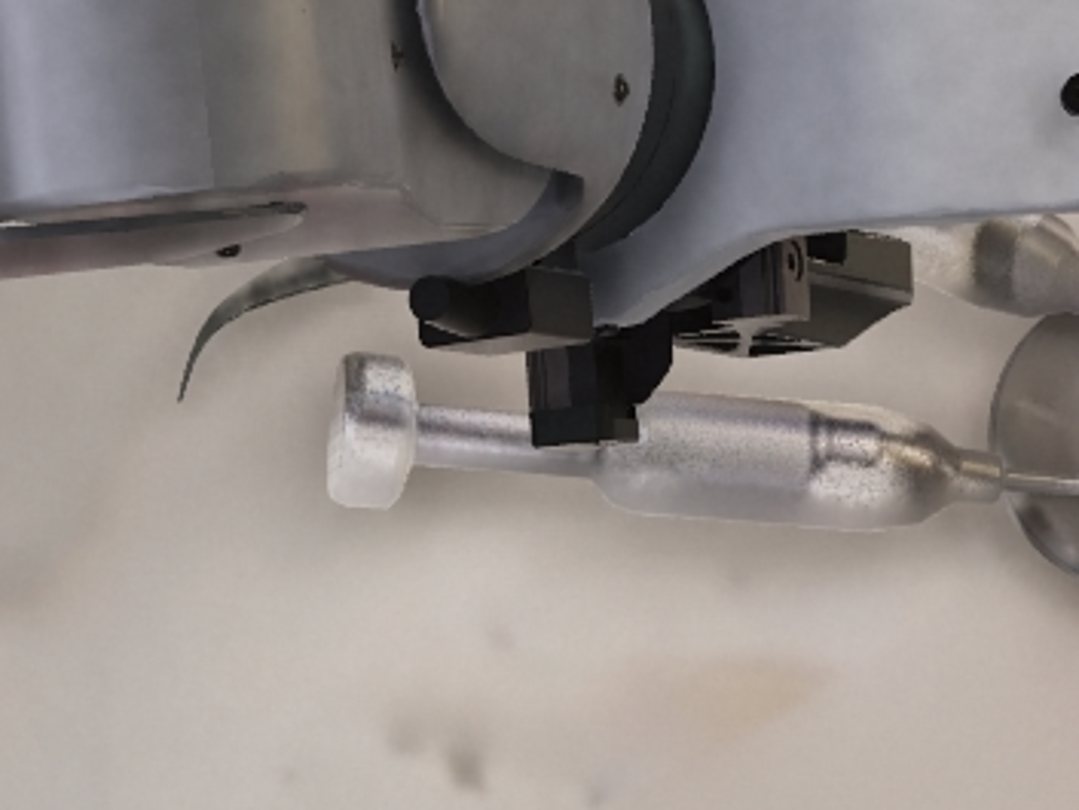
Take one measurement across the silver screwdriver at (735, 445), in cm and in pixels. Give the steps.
Real size: about 2.0 cm
Opposite edges: (732, 522), (738, 394)
Apparent size = sqrt((738 - 732)^2 + (522 - 394)^2) = 128 px
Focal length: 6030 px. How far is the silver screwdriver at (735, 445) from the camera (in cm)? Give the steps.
Distance = focal length * real size / apparent size = 6030 * 2.0 / 128 = 94.2 cm
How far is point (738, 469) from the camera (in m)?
0.929
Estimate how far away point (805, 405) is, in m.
0.937
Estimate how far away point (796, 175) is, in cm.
76.9
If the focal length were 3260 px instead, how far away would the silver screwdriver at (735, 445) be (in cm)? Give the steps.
Distance = focal length * real size / apparent size = 3260 * 2.0 / 128 = 50.9 cm
